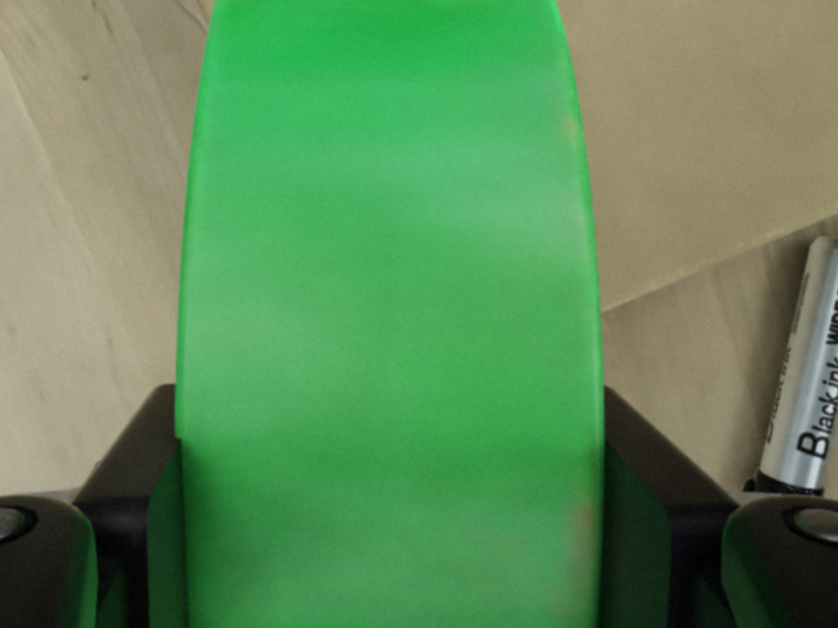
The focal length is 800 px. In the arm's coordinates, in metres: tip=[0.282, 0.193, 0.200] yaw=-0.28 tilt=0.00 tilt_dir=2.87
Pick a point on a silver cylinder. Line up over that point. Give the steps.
Silver cylinder: pixel (795, 423)
Going straight down, the gripper lands at: (365, 299)
Error right in the image ≈ 0.156 m
Error up in the image ≈ -0.057 m
Image right, in the arm's axes = (cos(yaw), sin(yaw)) = (cos(-0.28), sin(-0.28)) = (0.961, -0.276)
Image up, in the arm's axes = (-sin(yaw), cos(yaw)) = (0.276, 0.961)
Move = error right × image right + error up × image up = 0.156 × (0.961, -0.276) + (-0.057) × (0.276, 0.961) = (0.134, -0.098) m
Goal = tip + move = (0.282, 0.193) + (0.134, -0.098) = (0.416, 0.095) m
Length of the move = √(0.134² + (-0.098)²) = 0.166 m
Lined up already (within 0.02 m)? 0.166 ≥ 0.02, so no
